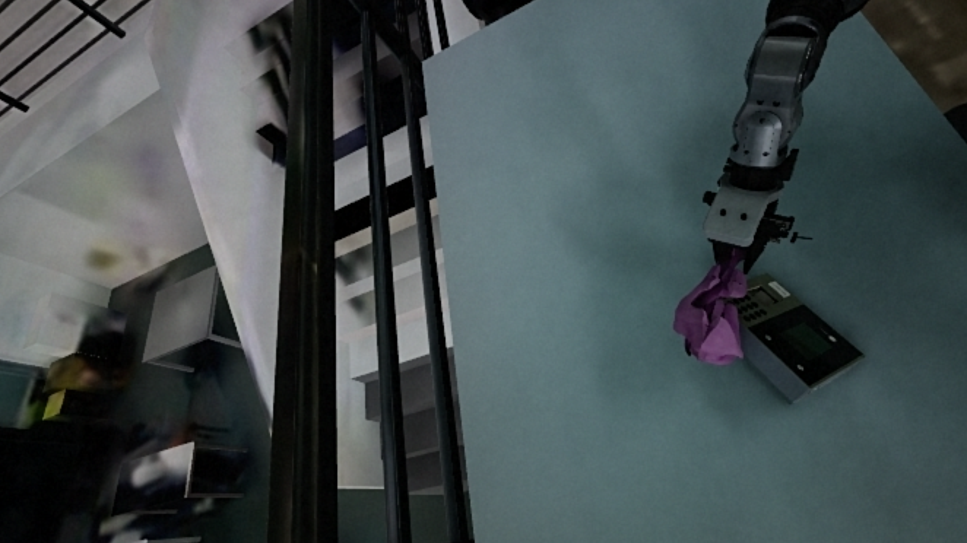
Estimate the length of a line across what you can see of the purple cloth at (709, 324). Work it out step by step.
Real size ≈ 11.1 cm
Edges: (707, 361), (713, 265)
Apparent size = √((713 - 707)² + (361 - 265)²) = 96 px
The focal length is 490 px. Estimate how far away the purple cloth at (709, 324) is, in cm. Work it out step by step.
Distance from the camera = focal length × real size / apparent size = 490 × 11.1 / 96 = 56.7 cm
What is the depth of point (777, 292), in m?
0.65
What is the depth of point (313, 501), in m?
0.62
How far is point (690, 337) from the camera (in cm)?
53.9
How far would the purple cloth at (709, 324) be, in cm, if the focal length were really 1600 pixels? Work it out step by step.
Distance from the camera = focal length × real size / apparent size = 1600 × 11.1 / 96 = 185.0 cm
